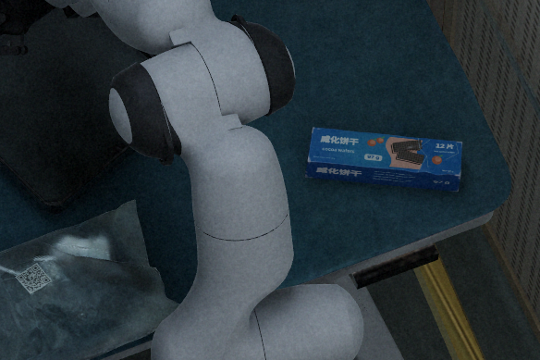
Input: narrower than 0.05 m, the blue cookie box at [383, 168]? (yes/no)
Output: no
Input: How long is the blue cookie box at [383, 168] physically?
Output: 0.2 m
